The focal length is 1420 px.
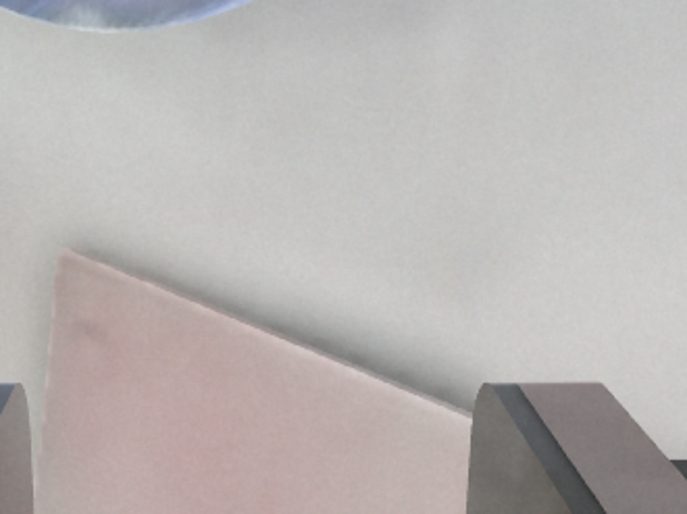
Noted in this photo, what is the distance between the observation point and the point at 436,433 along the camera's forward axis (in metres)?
0.225

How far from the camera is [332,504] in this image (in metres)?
0.242

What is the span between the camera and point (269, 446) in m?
0.249

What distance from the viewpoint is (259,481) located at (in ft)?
0.828

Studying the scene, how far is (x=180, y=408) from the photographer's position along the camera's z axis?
0.859 ft

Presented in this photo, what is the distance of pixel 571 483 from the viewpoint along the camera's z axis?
69 millimetres
